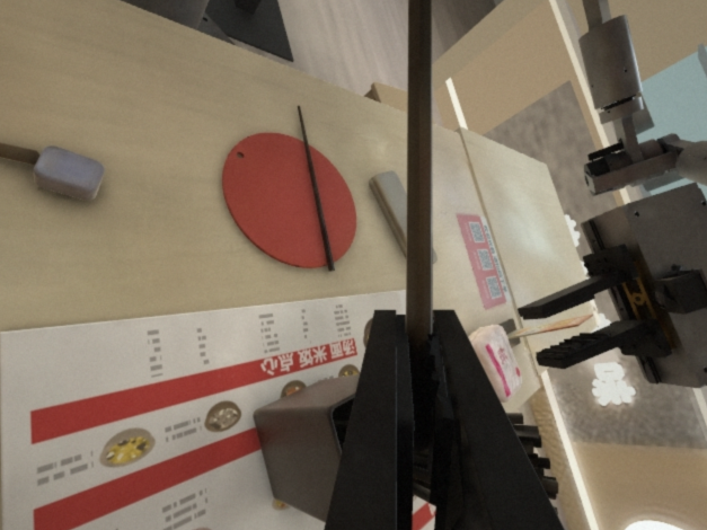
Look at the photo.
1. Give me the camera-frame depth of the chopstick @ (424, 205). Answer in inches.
3.3 in
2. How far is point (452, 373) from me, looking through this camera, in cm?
6.6 cm
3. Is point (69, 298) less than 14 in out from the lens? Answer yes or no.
yes
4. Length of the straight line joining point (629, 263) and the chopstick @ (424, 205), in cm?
23.4 cm
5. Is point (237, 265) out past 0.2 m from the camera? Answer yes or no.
yes
